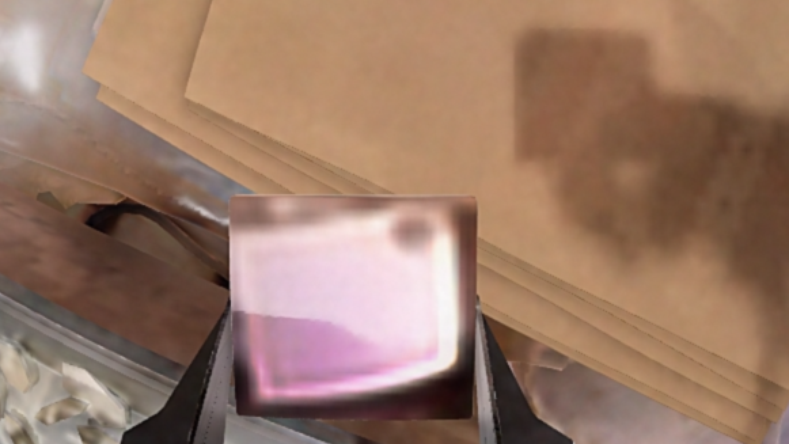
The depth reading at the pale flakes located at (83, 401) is 18.0cm.
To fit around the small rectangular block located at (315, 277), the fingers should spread 4.5cm.
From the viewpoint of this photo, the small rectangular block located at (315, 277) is 11.4cm away.
